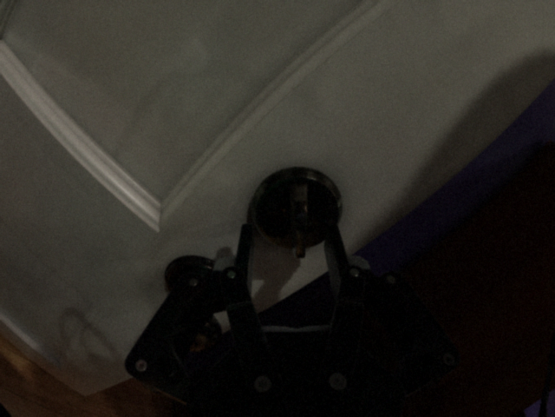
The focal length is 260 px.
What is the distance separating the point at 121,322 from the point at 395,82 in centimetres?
37.1

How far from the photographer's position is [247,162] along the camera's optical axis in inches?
6.54

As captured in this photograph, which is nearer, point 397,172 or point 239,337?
point 239,337

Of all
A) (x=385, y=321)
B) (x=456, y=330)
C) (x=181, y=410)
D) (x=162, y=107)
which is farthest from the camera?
(x=181, y=410)

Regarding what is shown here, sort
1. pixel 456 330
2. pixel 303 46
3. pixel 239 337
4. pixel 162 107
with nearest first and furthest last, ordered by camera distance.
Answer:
pixel 239 337
pixel 303 46
pixel 162 107
pixel 456 330

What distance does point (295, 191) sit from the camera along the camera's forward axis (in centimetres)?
15.4

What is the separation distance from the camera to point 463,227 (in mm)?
464

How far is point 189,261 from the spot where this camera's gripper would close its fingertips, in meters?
0.089

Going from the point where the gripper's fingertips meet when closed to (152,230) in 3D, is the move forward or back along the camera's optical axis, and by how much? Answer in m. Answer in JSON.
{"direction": "forward", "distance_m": 0.027}

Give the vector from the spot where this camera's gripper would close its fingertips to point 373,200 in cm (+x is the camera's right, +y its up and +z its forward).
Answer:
(5.9, 2.2, 0.8)

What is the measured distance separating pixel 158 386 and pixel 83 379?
67.9 centimetres

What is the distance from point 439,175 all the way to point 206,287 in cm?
16.9

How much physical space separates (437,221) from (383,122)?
0.424 m

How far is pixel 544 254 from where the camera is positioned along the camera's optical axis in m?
0.298

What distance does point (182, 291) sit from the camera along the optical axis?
0.370 feet

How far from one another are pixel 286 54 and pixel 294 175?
7.8 cm

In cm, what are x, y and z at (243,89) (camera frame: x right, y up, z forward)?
(-2.2, 7.8, 15.8)

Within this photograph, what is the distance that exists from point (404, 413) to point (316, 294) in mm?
325

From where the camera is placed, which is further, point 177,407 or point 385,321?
point 177,407

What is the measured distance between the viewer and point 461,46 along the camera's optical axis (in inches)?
4.66

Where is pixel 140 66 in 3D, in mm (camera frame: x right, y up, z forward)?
(-96, 99, 148)

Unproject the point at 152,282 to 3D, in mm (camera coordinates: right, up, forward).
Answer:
(-120, -71, 226)

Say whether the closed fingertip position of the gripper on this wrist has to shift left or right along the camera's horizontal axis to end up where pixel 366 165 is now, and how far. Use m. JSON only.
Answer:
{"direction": "right", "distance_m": 0.050}

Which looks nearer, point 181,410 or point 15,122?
point 15,122

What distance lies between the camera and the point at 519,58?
0.113m

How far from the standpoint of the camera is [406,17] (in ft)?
0.377

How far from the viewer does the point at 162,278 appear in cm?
22.2
